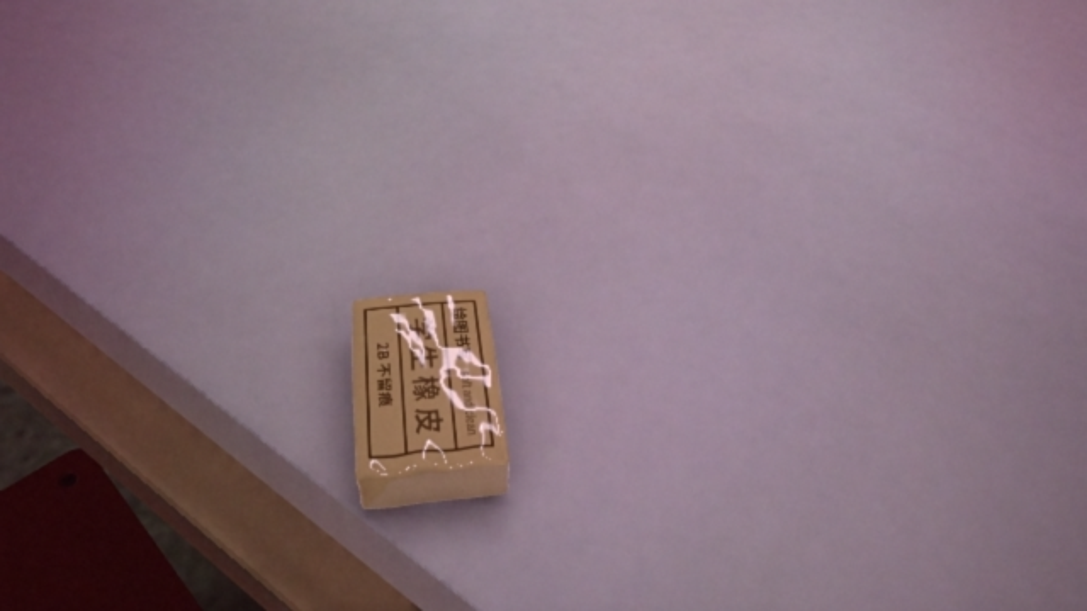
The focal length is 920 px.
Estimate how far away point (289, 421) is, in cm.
14.7
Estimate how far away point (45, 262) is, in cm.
16.5
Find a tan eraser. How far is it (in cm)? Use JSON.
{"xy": [406, 442], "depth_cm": 13.3}
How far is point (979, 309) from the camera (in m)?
0.169
